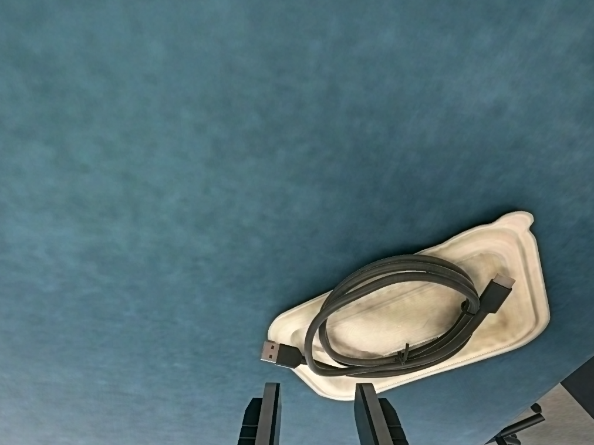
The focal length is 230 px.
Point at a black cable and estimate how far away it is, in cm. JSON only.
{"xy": [385, 364], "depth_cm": 17.8}
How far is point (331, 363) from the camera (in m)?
0.194
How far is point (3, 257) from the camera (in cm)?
15.2
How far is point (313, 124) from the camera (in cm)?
11.2
